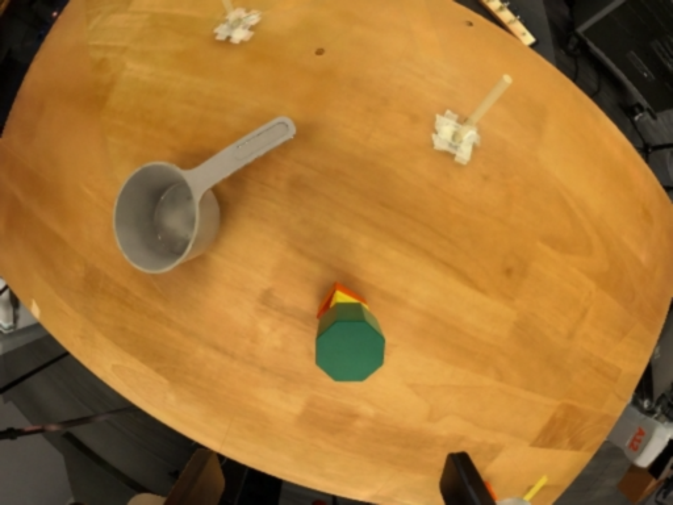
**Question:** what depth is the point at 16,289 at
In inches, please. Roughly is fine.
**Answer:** 10

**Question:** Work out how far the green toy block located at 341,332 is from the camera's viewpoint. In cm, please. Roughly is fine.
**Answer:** 15

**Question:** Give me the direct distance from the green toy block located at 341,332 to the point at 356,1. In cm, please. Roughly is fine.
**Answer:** 32

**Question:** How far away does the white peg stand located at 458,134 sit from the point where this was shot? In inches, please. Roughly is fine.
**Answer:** 9

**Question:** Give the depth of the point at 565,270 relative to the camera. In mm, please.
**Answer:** 256

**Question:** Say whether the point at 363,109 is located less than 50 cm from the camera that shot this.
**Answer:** Yes.

